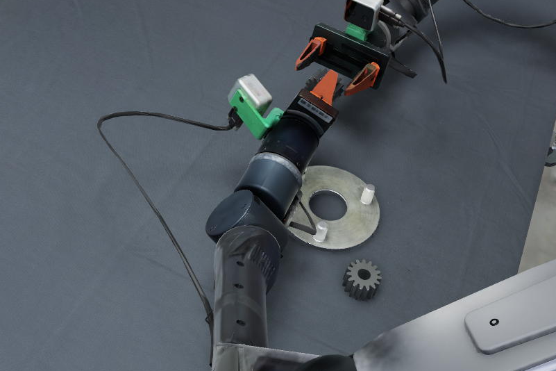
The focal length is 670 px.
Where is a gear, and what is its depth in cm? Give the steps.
Position in the image: (355, 281)
Edge pixels: (354, 299), (368, 262)
Apparent size = √((368 - 354)² + (299 - 262)²) = 40 px
Actual size ≈ 4.6 cm
Distance = focal length · actual size / apparent size = 670 · 4.6 / 40 = 77.0 cm
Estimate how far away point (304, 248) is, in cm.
83.1
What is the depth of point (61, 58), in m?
1.011
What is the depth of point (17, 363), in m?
0.689
